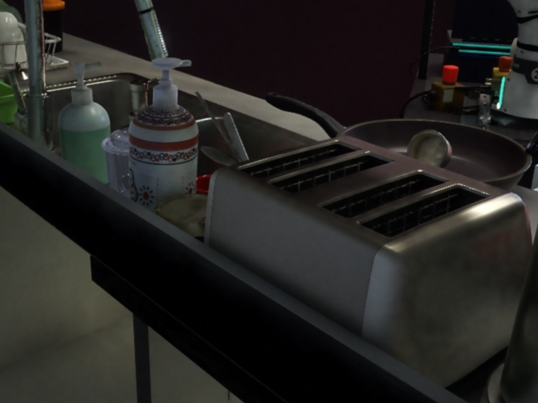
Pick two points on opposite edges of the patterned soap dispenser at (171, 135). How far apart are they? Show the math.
Real size ≈ 8.5 cm
Opposite edges: (128, 135), (198, 135)
Size in pixels = 198 − 128 = 70 px
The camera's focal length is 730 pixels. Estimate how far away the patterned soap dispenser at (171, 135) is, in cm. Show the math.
Depth = focal length × real size / size in pixels = 730 × 8.5 / 70 = 88.6 cm
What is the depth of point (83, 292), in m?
2.140
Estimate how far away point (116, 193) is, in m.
0.886
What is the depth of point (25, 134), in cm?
140.0
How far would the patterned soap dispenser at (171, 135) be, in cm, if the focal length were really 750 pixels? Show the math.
Depth = focal length × real size / size in pixels = 750 × 8.5 / 70 = 91.1 cm
